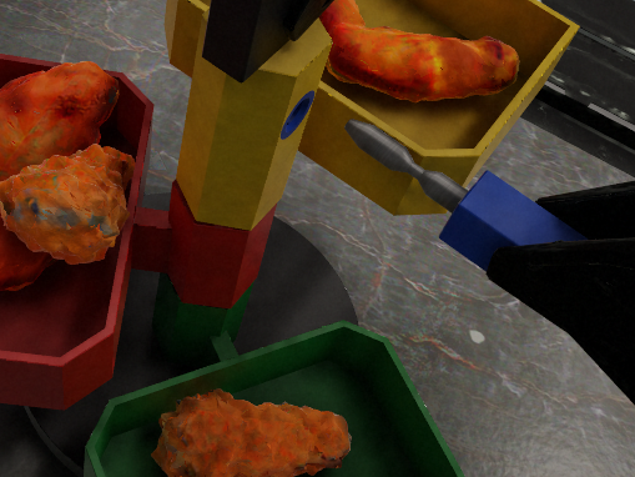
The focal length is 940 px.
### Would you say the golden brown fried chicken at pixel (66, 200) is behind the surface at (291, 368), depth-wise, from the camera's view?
No.

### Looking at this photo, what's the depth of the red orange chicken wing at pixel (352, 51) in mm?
338 mm.

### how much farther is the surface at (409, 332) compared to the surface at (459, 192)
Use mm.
175 mm.

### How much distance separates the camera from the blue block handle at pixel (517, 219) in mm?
262 mm.

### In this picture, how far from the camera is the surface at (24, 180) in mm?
300 mm.

